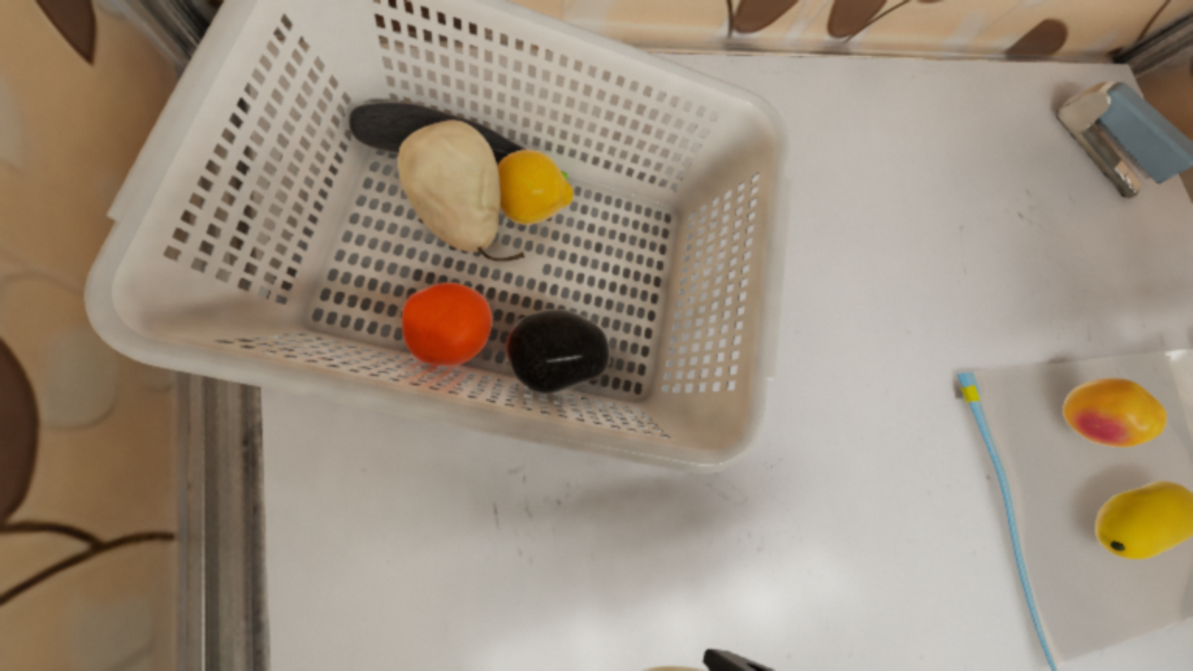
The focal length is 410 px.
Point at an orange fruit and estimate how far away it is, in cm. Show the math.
Position in the image: (443, 316)
Edges: (447, 282), (447, 366)
Apparent size = 366 - 282 = 84 px
Actual size ~ 5.7 cm
Depth = focal length * actual size / apparent size = 410 * 5.7 / 84 = 27.8 cm
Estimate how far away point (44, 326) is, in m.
0.22
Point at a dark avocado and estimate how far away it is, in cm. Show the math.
Position in the image: (533, 348)
Edges: (509, 364), (604, 333)
Apparent size = sqrt((604 - 509)**2 + (364 - 333)**2) = 100 px
Actual size ~ 7.0 cm
Depth = focal length * actual size / apparent size = 410 * 7.0 / 100 = 28.7 cm
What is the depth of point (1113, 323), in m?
0.47
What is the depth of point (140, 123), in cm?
31.0
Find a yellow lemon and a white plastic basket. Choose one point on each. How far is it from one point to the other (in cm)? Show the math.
Yellow lemon: at (535, 194), depth ~ 29.5 cm
White plastic basket: at (146, 325), depth ~ 19.0 cm
Offset in the image plane ~ 19.2 cm
Depth offset = 29.5 - 19.0 = 10.5 cm
Distance = sqrt(offset in the image plane**2 + depth offset**2) = sqrt(19.2**2 + 10.5**2) = 21.9 cm
